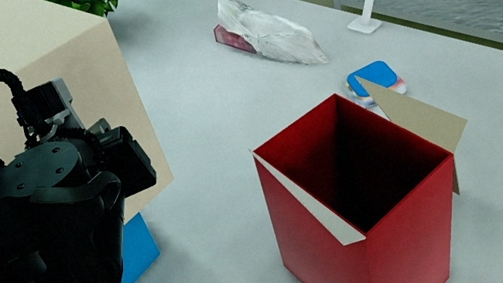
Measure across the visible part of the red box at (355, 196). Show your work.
Physical span ≈ 24.9 cm
Edge pixels: (262, 188), (451, 205)
Span in the image = √((451 - 262)² + (205 - 188)²) = 190 px
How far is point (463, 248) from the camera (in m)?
0.768
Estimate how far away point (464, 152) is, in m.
0.930
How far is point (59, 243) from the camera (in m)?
0.363
